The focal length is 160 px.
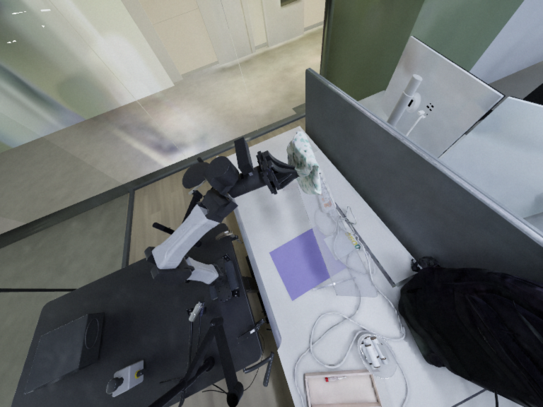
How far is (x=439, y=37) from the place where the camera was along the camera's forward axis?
3.838 feet

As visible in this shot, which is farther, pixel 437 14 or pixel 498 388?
pixel 437 14

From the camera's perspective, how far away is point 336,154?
3.601 ft

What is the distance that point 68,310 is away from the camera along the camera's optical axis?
909 millimetres

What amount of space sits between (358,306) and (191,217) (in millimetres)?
796

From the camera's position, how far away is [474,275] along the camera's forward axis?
1.488 ft

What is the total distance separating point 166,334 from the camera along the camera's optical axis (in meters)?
0.77

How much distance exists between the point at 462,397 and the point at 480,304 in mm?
465

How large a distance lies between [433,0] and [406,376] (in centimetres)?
198.7

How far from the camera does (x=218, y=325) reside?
0.59m

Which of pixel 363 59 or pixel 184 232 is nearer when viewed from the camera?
pixel 184 232

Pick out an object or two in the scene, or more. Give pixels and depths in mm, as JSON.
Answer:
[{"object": "purple sheet", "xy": [309, 266], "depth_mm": 823}, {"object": "transparent screen", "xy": [352, 271], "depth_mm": 519}, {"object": "black backpack", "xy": [465, 321], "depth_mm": 466}, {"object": "dark grey box", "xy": [64, 342], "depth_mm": 741}, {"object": "green patterned cloth", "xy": [310, 179], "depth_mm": 455}]

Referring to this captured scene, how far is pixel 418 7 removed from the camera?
3.237ft

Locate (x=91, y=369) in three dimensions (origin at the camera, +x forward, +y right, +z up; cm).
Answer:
(75.0, -85.5, -79.1)

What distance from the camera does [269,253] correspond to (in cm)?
88.7

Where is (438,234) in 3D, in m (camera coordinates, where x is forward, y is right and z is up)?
(0.643, 0.679, -0.128)

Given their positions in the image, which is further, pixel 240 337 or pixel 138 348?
pixel 138 348

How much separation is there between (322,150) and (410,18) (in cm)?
97.2
